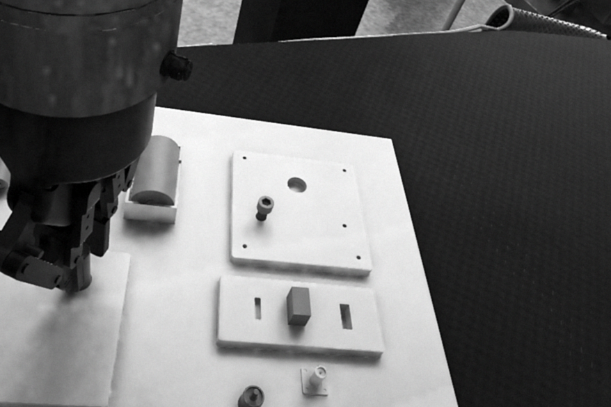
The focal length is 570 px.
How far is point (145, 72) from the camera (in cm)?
21.3
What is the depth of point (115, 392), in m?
0.347
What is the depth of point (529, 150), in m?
0.599
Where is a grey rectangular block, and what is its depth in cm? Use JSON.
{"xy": [302, 315], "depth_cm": 38.1}
